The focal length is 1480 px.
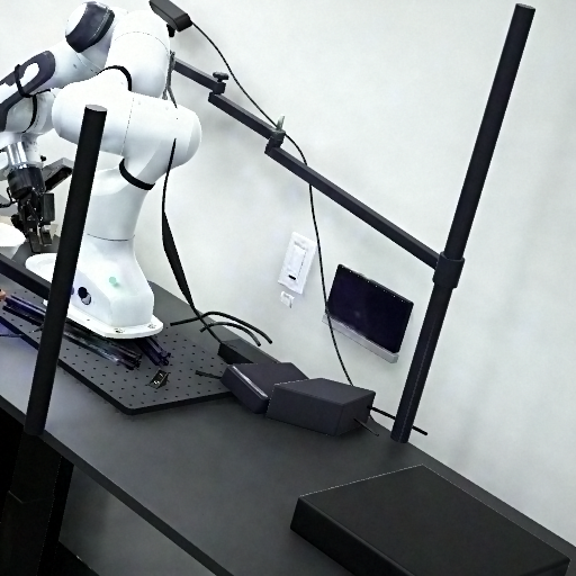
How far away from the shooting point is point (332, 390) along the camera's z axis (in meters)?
2.547

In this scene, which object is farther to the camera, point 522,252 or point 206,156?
point 206,156

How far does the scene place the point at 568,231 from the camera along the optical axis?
8.231ft

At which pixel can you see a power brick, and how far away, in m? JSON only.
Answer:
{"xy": [300, 406], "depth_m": 2.512}

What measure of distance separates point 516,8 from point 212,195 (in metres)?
0.981

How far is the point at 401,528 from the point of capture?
2.146 metres

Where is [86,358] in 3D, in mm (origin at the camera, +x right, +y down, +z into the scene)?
(-344, 120, 2519)

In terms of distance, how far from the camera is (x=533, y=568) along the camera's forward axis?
2.136 meters

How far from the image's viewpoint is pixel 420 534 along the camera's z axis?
2142 millimetres

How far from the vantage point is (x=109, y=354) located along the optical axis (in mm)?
2540

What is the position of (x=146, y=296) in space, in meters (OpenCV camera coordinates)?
(-0.245, 0.015, 2.570)

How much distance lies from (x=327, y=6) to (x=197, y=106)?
1.363 ft

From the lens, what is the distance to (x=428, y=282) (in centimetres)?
272.8

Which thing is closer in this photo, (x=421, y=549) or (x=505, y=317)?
(x=421, y=549)

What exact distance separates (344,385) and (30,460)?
622mm

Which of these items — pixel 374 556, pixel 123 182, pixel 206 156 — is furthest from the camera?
pixel 206 156

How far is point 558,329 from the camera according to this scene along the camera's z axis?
253.7cm

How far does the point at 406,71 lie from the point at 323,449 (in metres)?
0.734

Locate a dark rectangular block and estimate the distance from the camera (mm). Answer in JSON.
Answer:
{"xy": [262, 380], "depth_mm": 2556}
